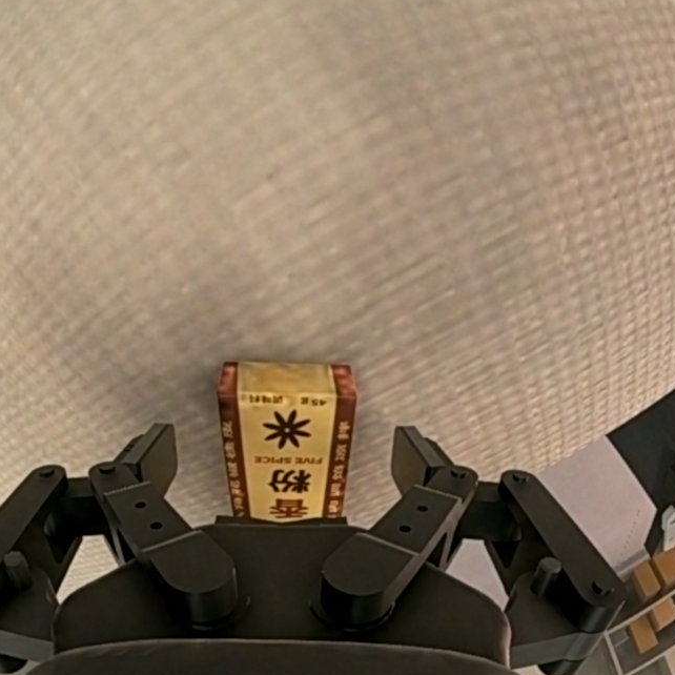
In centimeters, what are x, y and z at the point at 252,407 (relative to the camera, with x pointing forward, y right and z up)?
(14.1, -3.1, -2.6)

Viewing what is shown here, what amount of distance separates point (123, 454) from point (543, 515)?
4.99 inches

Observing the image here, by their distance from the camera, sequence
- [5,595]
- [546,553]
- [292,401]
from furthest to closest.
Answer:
[292,401], [546,553], [5,595]

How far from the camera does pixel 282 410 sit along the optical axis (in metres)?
0.14

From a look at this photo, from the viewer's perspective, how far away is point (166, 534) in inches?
2.46

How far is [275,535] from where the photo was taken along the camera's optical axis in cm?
7.5

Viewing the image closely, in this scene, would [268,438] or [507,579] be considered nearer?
[507,579]

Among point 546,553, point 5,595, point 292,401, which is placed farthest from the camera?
point 292,401

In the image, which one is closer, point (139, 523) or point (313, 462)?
point (139, 523)

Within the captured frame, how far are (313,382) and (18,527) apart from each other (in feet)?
0.36

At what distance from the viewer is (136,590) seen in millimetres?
52

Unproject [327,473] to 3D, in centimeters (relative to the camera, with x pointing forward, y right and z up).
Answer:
(16.3, -0.4, -5.9)

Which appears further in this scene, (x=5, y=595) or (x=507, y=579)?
(x=507, y=579)

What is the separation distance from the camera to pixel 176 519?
68 mm

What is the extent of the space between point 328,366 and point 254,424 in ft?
0.12

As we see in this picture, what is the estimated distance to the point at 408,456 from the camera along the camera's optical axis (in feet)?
0.42

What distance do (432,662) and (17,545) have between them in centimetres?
8.4

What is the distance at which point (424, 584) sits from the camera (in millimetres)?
62

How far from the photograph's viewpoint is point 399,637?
1.92 inches

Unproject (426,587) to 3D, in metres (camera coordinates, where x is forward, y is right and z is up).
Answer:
(0.061, 0.018, -0.046)

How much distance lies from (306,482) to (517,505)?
10.1 centimetres

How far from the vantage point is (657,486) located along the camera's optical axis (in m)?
0.31

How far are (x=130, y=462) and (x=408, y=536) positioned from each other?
8.2 centimetres
